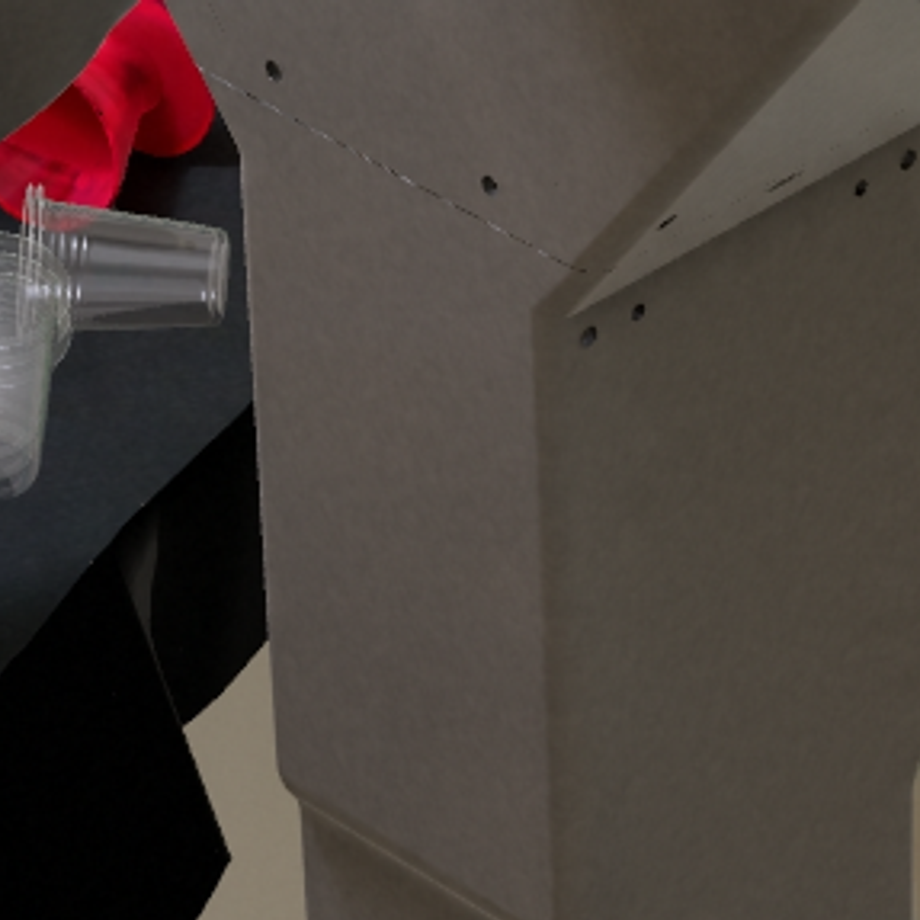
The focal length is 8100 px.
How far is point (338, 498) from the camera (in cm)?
277.3
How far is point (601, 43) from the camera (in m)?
2.552
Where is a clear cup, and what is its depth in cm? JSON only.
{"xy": [136, 286], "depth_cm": 338.9}
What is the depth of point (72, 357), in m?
3.401
